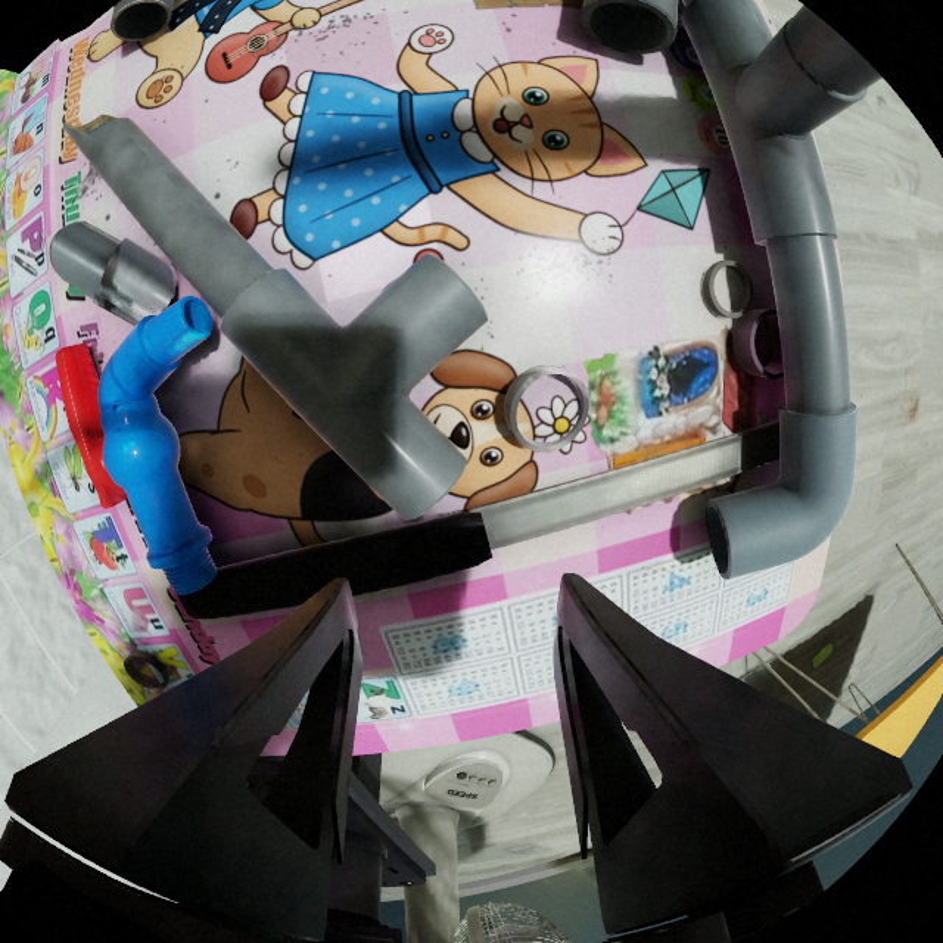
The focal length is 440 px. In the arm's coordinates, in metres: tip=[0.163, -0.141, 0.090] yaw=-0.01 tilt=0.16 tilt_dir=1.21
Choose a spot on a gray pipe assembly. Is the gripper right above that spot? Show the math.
Gray pipe assembly: pixel (819, 411)
Spot straight below the gripper: (444, 505)
Offset right in the picture ≈ 0.126 m
Offset up in the picture ≈ 0.039 m
Picture right, in the arm's axes = (cos(yaw), sin(yaw)) = (cos(-0.01), sin(-0.01)) = (1.000, -0.010)
Picture up, in the arm's axes = (-sin(yaw), cos(yaw)) = (0.010, 1.000)
Move = offset right × picture right + offset up × picture up = 0.126 × (1.000, -0.010) + 0.039 × (0.010, 1.000) = (0.126, 0.038) m
New position = tip + move = (0.163, -0.141) + (0.126, 0.038) = (0.289, -0.103) m
Length of the move = √(0.126² + 0.038²) = 0.132 m
Lined up (within 0.02 m)? 0.132 ≥ 0.02, so no
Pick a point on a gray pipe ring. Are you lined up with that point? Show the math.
Gray pipe ring: pixel (526, 380)
Spot straight below the gripper: (444, 505)
Offset right in the picture ≈ 0.026 m
Offset up in the picture ≈ 0.044 m
Picture right, in the arm's axes = (cos(yaw), sin(yaw)) = (cos(-0.01), sin(-0.01)) = (1.000, -0.010)
Picture up, in the arm's axes = (-sin(yaw), cos(yaw)) = (0.010, 1.000)
Move = offset right × picture right + offset up × picture up = 0.026 × (1.000, -0.010) + 0.044 × (0.010, 1.000) = (0.026, 0.044) m
New position = tip + move = (0.163, -0.141) + (0.026, 0.044) = (0.189, -0.097) m
Length of the move = √(0.026² + 0.044²) = 0.051 m
Lined up (within 0.02 m)? 0.051 ≥ 0.02, so no
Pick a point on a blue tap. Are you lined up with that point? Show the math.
Blue tap: pixel (112, 410)
Spot straight below the gripper: (444, 505)
Offset right in the picture ≈ -0.105 m
Offset up in the picture ≈ 0.046 m
Picture right, in the arm's axes = (cos(yaw), sin(yaw)) = (cos(-0.01), sin(-0.01)) = (1.000, -0.010)
Picture up, in the arm's axes = (-sin(yaw), cos(yaw)) = (0.010, 1.000)
Move = offset right × picture right + offset up × picture up = -0.105 × (1.000, -0.010) + 0.046 × (0.010, 1.000) = (-0.105, 0.047) m
New position = tip + move = (0.163, -0.141) + (-0.105, 0.047) = (0.058, -0.094) m
Length of the move = √((-0.105)² + 0.047²) = 0.115 m
Lined up (within 0.02 m)? 0.115 ≥ 0.02, so no
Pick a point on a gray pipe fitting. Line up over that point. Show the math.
Gray pipe fitting: pixel (153, 276)
Spot straight below the gripper: (444, 505)
Offset right in the picture ≈ -0.095 m
Offset up in the picture ≈ 0.088 m
Picture right, in the arm's axes = (cos(yaw), sin(yaw)) = (cos(-0.01), sin(-0.01)) = (1.000, -0.010)
Picture up, in the arm's axes = (-sin(yaw), cos(yaw)) = (0.010, 1.000)
Move = offset right × picture right + offset up × picture up = -0.095 × (1.000, -0.010) + 0.088 × (0.010, 1.000) = (-0.094, 0.089) m
New position = tip + move = (0.163, -0.141) + (-0.094, 0.089) = (0.069, -0.052) m
Length of the move = √((-0.094)² + 0.089²) = 0.129 m
Lined up before the move (within 0.02 m)? 0.129 ≥ 0.02, so no
